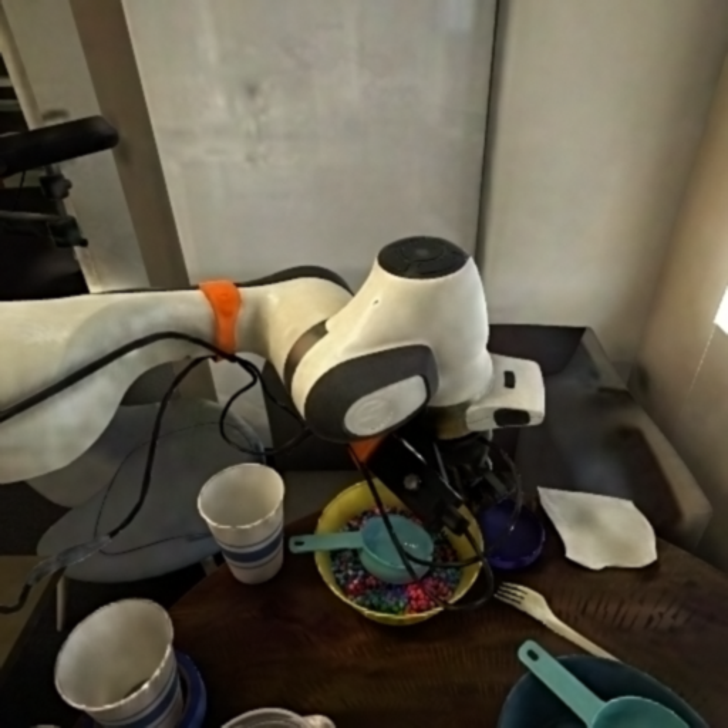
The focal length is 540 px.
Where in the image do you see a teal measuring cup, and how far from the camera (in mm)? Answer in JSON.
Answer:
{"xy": [568, 690], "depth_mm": 429}

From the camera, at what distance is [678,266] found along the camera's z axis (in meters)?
1.596

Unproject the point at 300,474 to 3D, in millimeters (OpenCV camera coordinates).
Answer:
(-201, 351, 1703)

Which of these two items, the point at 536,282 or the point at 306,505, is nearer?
the point at 306,505

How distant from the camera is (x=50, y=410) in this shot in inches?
11.72

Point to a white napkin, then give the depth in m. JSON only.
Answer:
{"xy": [587, 516], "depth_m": 0.645}

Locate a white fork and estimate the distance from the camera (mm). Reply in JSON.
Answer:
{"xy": [538, 605], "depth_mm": 549}

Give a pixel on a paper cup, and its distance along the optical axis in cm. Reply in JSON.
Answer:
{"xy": [122, 634], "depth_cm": 47.1}

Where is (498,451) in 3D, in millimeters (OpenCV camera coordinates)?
(122, 80, 487)

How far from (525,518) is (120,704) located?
461 mm

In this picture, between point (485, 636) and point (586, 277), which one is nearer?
point (485, 636)

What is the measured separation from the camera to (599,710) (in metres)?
0.416

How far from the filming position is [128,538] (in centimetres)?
141.2

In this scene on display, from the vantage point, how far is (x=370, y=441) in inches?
19.73

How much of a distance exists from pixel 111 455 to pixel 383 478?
1.430m

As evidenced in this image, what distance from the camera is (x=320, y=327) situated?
1.360 feet

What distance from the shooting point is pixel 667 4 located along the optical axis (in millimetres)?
1318

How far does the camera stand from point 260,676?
511mm

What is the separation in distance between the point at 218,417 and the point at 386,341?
1.528 meters

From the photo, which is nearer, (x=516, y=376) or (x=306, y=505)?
(x=516, y=376)

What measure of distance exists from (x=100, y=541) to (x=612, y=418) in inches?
46.85
